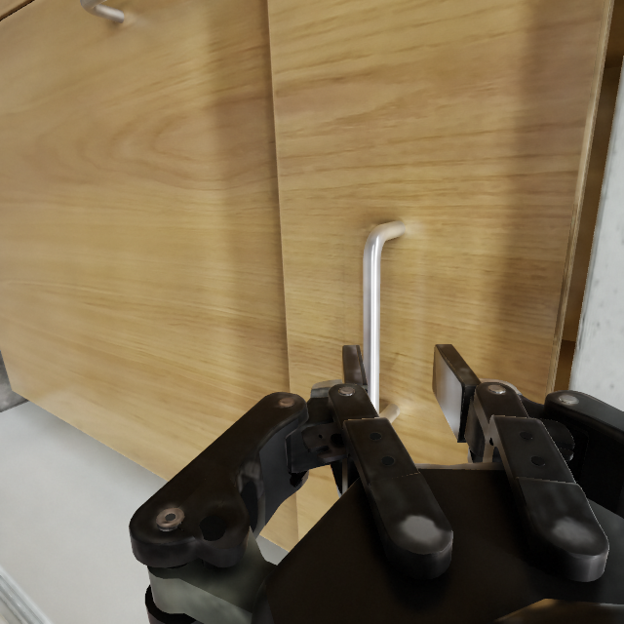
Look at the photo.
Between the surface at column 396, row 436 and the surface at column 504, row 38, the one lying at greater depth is the surface at column 504, row 38.
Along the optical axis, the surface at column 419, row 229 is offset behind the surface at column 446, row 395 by 1.9 inches.
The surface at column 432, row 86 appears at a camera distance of 7.1 inches.
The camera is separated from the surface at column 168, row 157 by 12.1 inches.
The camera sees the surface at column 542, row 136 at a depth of 6.4 inches.
